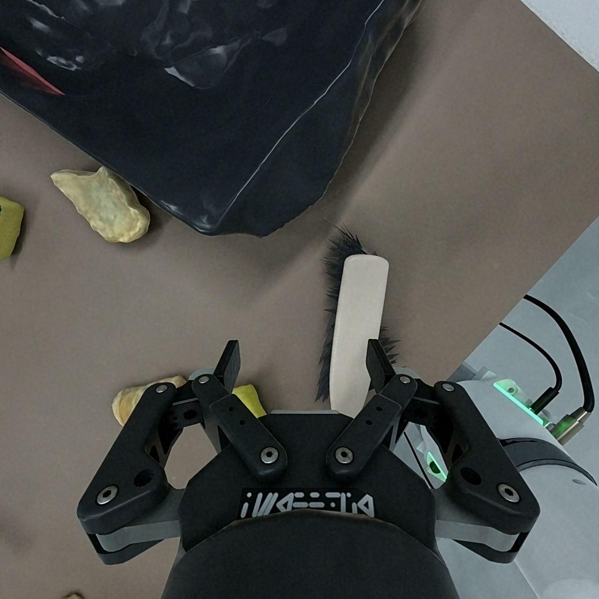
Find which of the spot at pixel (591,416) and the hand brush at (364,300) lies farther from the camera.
the spot at pixel (591,416)
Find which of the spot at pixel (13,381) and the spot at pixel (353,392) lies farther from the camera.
the spot at pixel (13,381)
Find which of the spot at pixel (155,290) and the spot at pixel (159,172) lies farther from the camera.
the spot at pixel (155,290)
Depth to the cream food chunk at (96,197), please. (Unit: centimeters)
approximately 23.6 centimetres
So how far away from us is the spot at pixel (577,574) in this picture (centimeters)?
approximately 20.1 centimetres
